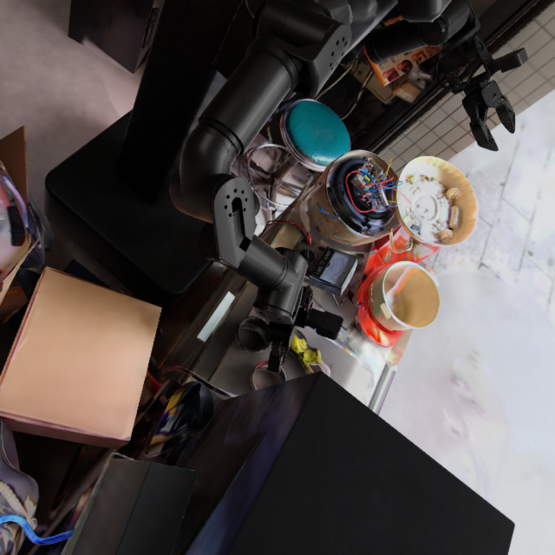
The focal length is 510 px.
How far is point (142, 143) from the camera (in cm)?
157.4
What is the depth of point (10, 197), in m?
1.107
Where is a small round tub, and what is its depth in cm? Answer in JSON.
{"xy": [250, 328], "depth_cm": 127.8}
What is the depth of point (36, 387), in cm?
97.1
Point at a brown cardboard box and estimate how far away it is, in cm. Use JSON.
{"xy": [69, 381], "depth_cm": 101.0}
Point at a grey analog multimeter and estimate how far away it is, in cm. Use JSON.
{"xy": [321, 263], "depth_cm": 133.0}
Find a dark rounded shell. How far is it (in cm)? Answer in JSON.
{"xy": [177, 420], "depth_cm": 104.7}
